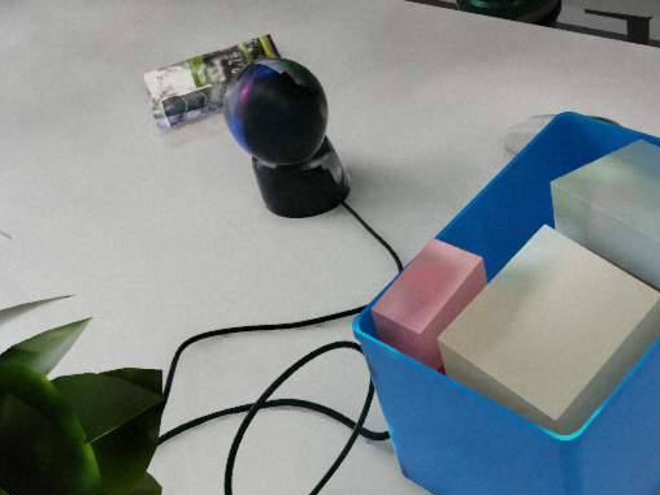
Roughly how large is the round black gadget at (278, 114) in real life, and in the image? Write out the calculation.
Actual size ≈ 15.2 cm
Opposite edges: (253, 61), (325, 212)
Size in the image = √((325 − 253)² + (212 − 61)²) = 167 px
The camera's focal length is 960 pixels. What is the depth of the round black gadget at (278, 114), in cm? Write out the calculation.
Depth = focal length × actual size / size in the image = 960 × 15.2 / 167 = 87.4 cm
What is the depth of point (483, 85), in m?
1.04
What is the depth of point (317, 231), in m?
0.89
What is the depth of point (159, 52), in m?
1.23
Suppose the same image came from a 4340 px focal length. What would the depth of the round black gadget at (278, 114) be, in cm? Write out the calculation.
Depth = focal length × actual size / size in the image = 4340 × 15.2 / 167 = 395.0 cm
